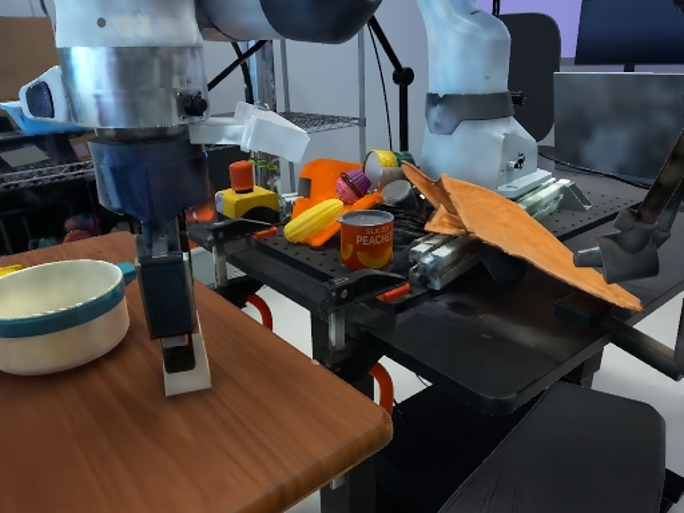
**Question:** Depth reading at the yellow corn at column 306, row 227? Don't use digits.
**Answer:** sixty-nine centimetres

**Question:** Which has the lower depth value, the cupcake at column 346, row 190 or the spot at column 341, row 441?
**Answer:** the spot at column 341, row 441

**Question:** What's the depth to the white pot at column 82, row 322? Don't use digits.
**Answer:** forty-three centimetres

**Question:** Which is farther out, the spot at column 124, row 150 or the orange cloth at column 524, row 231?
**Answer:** the orange cloth at column 524, row 231

